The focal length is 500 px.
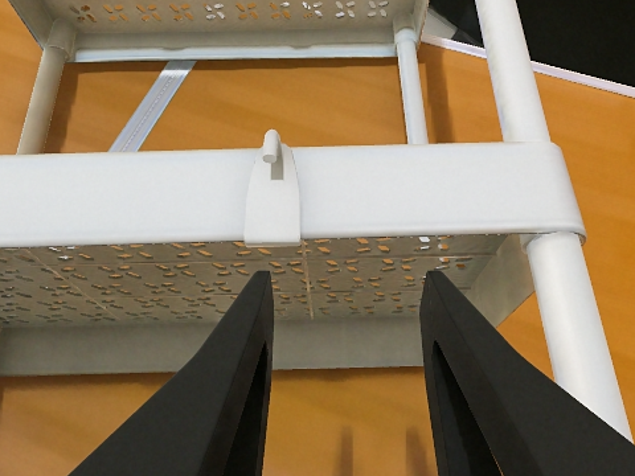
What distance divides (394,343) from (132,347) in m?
0.171

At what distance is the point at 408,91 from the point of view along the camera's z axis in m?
0.394

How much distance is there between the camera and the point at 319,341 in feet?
1.068

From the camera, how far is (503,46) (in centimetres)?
18.8

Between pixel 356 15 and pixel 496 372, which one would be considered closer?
pixel 496 372

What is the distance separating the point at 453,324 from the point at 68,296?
0.841 ft

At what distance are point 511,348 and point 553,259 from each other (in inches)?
3.27

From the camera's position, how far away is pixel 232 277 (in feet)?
0.854

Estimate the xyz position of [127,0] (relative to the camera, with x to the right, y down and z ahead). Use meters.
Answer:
(-0.156, -0.195, 0.419)

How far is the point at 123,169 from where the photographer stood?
0.541 ft

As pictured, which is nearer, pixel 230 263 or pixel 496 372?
pixel 496 372

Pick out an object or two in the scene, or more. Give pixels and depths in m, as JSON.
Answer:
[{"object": "white plastic clip", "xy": [275, 205], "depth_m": 0.153}]

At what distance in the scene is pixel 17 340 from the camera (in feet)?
1.086

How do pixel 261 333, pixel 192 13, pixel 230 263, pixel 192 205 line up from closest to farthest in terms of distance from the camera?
pixel 261 333 → pixel 192 205 → pixel 230 263 → pixel 192 13

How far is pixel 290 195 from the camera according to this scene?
154mm

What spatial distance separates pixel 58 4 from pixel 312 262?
1.127 feet

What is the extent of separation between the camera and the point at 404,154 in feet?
0.544

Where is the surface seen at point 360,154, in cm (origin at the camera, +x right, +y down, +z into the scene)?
(1.4, -2.8, 16.6)
